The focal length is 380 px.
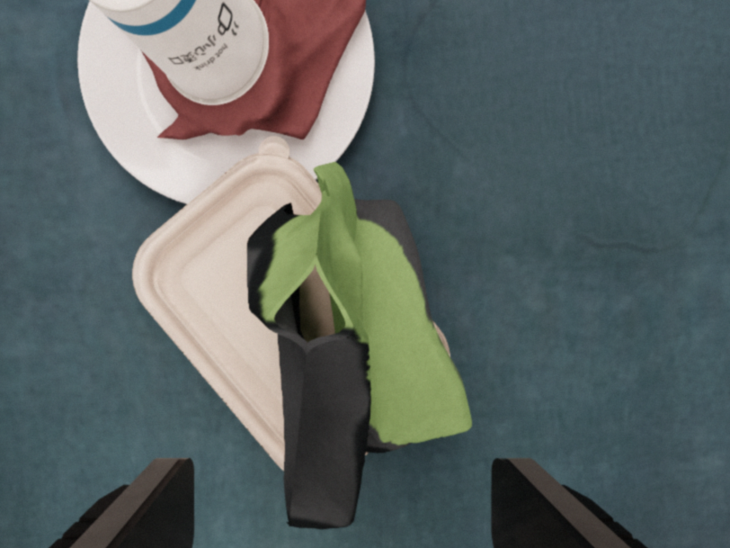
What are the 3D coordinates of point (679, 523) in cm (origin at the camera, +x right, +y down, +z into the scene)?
(22.8, 18.3, 30.5)

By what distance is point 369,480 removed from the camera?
0.281 meters

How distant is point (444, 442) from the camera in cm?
28.6

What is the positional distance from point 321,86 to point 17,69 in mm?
221

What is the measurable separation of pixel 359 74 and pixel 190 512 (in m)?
0.265

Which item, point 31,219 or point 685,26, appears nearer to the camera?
point 31,219

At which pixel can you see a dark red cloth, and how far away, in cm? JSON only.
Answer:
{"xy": [307, 22], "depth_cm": 24.8}

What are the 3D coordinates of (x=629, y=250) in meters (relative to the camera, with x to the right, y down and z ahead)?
(0.191, -0.017, 0.300)

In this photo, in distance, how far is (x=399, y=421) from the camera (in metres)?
0.203

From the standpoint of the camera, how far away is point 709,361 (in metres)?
0.306

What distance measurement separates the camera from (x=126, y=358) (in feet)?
0.860

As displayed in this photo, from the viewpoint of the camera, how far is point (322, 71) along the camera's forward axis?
260 mm

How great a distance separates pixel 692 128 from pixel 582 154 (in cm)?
8.3

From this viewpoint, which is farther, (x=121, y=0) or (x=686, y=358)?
(x=686, y=358)

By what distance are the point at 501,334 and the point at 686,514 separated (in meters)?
0.190

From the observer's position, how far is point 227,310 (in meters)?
0.204

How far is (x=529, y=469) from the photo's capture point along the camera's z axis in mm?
77

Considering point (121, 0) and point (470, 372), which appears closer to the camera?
point (121, 0)
